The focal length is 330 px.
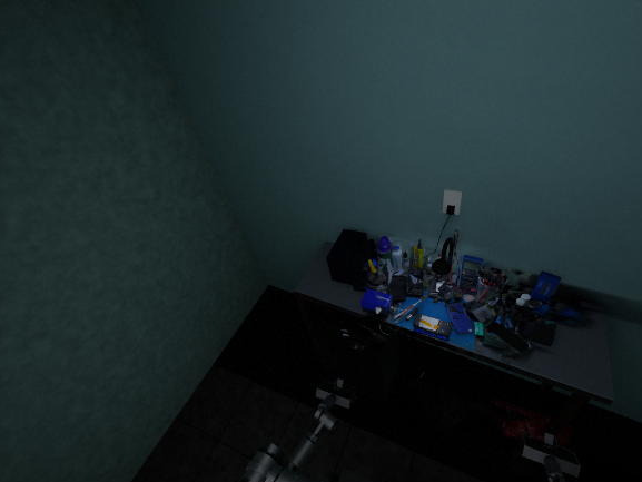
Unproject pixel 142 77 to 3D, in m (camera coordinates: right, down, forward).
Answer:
(-0.868, -0.797, 1.642)

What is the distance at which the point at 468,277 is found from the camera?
153.1cm

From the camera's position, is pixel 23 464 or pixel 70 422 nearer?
pixel 23 464

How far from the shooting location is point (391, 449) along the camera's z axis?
1.811 meters

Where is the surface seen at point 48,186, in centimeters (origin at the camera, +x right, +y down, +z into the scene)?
(-111.2, -22.1, 137.0)

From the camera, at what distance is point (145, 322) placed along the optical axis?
1.869 meters

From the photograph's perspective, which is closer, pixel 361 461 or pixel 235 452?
pixel 361 461

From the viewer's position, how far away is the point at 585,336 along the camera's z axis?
1313 mm

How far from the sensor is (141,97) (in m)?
1.652

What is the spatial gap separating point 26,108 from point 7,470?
1.491m

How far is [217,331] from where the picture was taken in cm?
242.0

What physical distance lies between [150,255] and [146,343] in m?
0.519

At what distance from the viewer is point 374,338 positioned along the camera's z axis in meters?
1.675

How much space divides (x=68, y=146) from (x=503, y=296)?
198.7 cm

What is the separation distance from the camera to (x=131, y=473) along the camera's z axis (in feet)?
6.404

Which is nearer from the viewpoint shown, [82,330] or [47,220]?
[47,220]

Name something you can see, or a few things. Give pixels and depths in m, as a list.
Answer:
- black box [346,267]: 1.665 m
- blue phone back cover [453,307]: 1.525 m
- blue silicone work mat [427,311]: 1.542 m

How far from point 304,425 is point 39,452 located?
1292 millimetres
